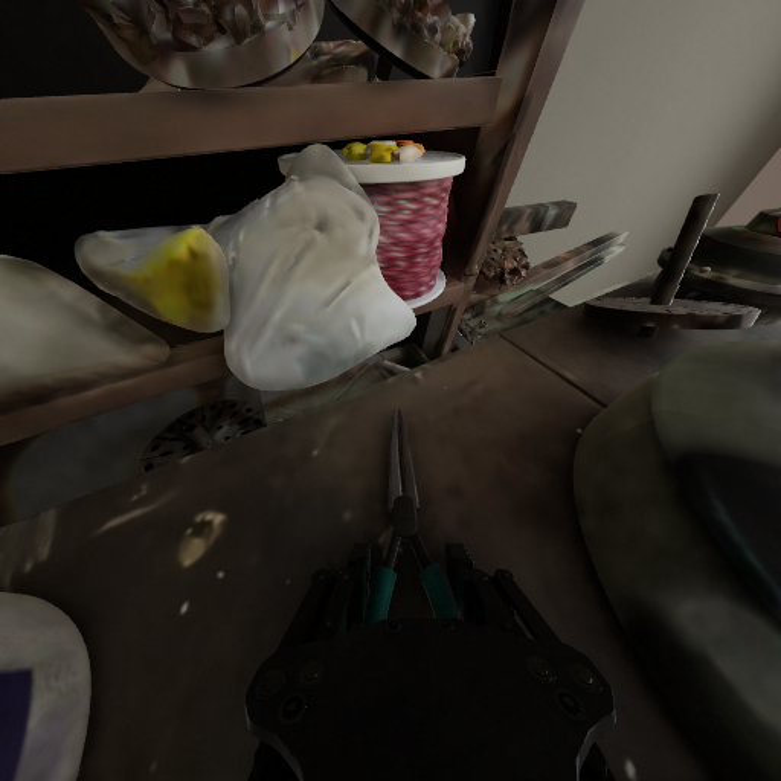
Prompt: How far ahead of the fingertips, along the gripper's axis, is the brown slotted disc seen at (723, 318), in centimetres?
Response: In the pointing direction, the distance still to close between the jaws and the brown slotted disc seen at (723, 318) is 7.9 cm.

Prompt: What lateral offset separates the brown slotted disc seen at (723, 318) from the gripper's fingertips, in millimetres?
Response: Measured sideways from the fingers, the position of the brown slotted disc seen at (723, 318) is 289 mm right.

